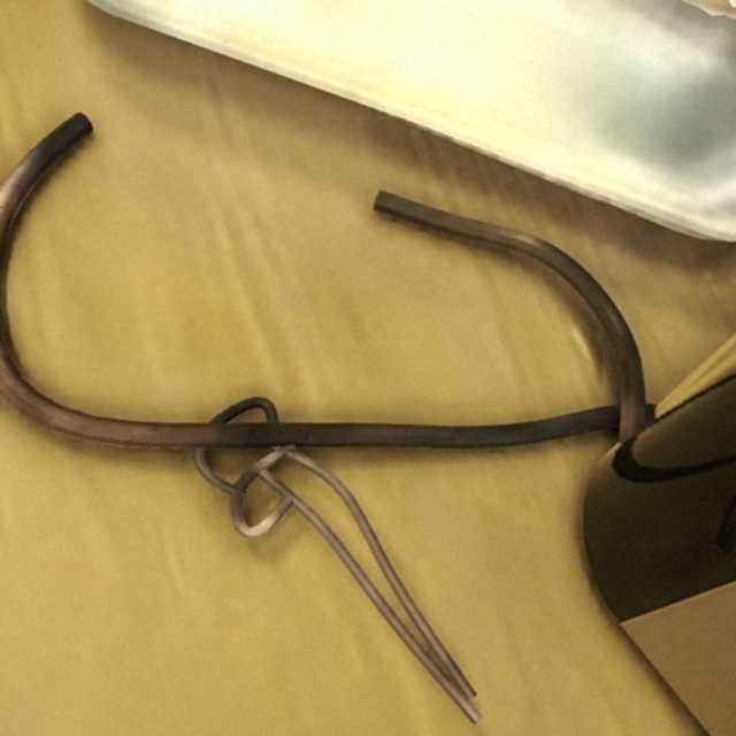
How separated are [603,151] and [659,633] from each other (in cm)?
12.9

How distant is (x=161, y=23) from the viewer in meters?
0.23

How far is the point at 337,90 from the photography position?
23.6cm

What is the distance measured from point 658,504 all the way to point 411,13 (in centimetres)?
14.0

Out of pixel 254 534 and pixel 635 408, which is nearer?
pixel 254 534

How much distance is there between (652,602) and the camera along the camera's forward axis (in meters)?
0.20

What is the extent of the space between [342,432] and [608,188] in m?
0.10

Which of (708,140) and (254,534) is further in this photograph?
(708,140)

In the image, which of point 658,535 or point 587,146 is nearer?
point 658,535

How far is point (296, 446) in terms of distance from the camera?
21.5cm

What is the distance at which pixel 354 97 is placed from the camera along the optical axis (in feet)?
0.78

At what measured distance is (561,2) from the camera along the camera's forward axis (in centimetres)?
23.5

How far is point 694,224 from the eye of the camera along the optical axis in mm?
249

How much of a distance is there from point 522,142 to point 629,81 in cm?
3.3

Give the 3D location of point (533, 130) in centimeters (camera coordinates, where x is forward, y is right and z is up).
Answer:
(24.4, 4.6, 6.6)

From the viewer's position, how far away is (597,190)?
0.25m

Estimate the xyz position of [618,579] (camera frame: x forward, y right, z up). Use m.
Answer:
(0.209, 0.059, -0.050)
